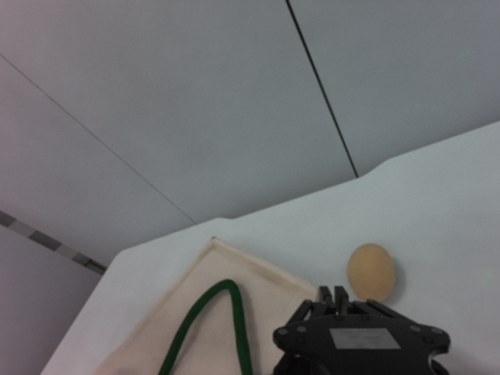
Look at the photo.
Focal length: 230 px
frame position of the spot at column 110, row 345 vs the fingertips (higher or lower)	Lower
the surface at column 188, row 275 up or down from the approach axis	Down
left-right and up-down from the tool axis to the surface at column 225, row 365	Left by 99 mm, down by 108 mm
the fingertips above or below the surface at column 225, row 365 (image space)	Above
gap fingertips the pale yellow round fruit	78 mm
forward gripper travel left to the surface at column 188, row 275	195 mm
